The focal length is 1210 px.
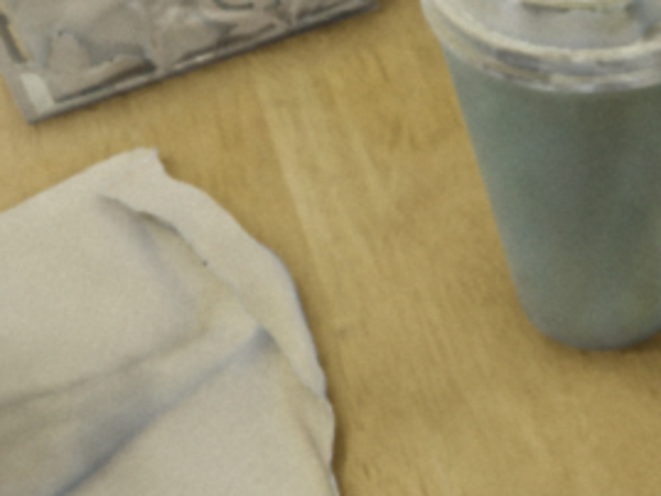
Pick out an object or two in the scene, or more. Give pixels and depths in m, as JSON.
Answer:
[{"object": "white towel", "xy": [163, 413], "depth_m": 0.403}, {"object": "green cup", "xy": [595, 182], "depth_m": 0.319}]

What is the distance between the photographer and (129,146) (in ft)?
1.647

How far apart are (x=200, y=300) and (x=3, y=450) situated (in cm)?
8.5

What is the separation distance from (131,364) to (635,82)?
21.1cm

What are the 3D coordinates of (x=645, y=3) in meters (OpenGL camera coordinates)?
(0.074, 0.057, -0.282)

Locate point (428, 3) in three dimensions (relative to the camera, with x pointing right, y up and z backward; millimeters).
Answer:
(26, 63, -314)

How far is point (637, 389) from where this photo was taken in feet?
1.251

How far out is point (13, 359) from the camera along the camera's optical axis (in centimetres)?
43.1

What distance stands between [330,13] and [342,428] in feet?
0.691

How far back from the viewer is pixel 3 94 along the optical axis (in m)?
0.539

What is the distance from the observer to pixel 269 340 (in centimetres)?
41.8

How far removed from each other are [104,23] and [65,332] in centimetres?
13.8

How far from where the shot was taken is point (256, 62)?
1.718 feet

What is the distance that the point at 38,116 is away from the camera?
1.697 ft

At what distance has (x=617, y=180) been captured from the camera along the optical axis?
12.51 inches
